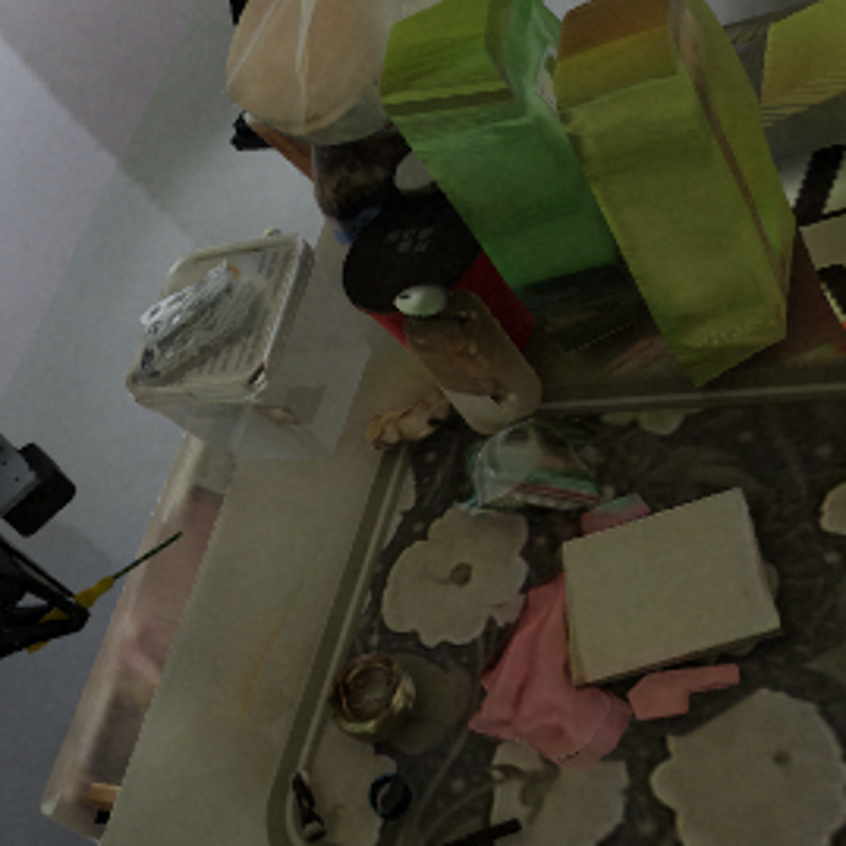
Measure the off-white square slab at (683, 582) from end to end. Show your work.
Physical size ~ 9.7 cm
Edge pixels: (569, 614), (763, 560)
Apparent size = sqrt((763 - 569)**2 + (614 - 560)**2) = 201 px
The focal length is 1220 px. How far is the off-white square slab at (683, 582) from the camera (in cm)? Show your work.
Depth = focal length * physical size / apparent size = 1220 * 9.7 / 201 = 58.9 cm
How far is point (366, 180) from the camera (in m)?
0.798
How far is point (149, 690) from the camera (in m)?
1.009
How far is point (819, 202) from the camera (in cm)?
53.7
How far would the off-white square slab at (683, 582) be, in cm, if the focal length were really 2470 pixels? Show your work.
Depth = focal length * physical size / apparent size = 2470 * 9.7 / 201 = 119.2 cm
